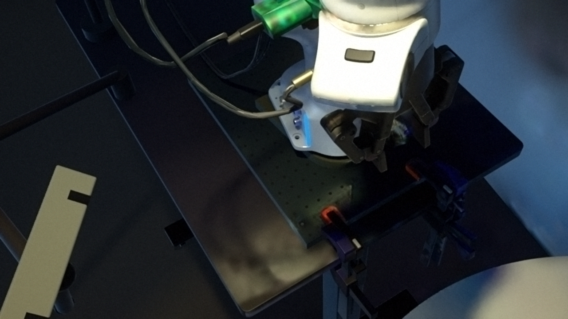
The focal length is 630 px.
What's the depth to point (271, 235)?
A) 1.1 meters
B) 0.6 meters
C) 1.9 meters
A)
Hey, which is nearer the camera, point (546, 62) or point (97, 227)?
A) point (546, 62)
B) point (97, 227)
A)
So how far away from us is point (550, 232) in this picture?
A) 2.1 meters
B) 5.3 meters
C) 8.3 meters
D) 3.4 meters
A)
Compare point (435, 165) with point (564, 84): which one is closer to the camera?
A) point (564, 84)
B) point (435, 165)
B)
What's the distance from my viewpoint to point (416, 282)?
A) 4.1 meters
B) 2.2 meters
B)
Point (271, 235) from point (546, 62), distance?
A) 0.5 meters
B) 0.7 meters
C) 1.1 meters
C)
